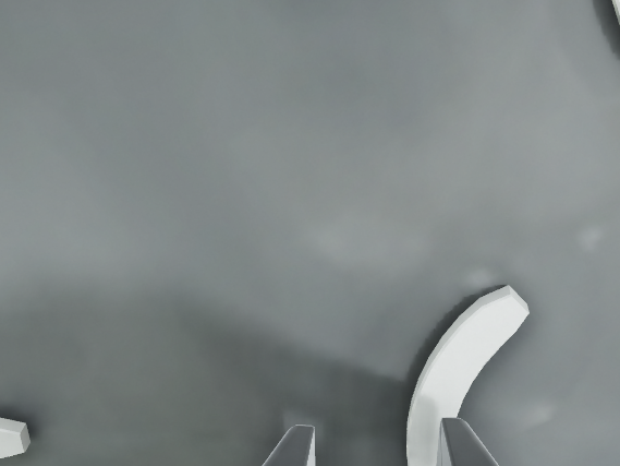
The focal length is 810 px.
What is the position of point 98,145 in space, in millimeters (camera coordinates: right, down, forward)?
(-26, -11, 102)

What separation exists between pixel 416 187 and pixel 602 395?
41mm

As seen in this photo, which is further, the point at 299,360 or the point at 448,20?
the point at 299,360

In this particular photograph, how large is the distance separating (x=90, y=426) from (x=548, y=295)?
0.231 feet

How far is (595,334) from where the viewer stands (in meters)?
0.108

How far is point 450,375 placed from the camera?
0.360ft

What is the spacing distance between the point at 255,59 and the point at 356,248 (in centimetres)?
2.8

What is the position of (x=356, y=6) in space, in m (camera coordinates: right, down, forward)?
(0.005, -0.025, 0.090)

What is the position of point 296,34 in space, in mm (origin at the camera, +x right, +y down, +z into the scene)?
(-1, -23, 92)

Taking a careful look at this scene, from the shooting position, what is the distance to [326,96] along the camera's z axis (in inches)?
3.76

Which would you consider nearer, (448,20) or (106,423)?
(448,20)

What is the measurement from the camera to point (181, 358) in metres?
0.116

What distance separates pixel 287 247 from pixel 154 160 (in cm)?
2.0

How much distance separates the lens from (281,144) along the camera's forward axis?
0.325ft

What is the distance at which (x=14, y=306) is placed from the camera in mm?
115

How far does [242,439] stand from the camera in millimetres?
123

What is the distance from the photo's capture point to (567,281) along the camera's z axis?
0.342 ft

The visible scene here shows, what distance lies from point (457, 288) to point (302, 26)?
4.0 centimetres

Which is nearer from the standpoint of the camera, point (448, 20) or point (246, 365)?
point (448, 20)

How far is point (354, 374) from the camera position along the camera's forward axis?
0.115 meters
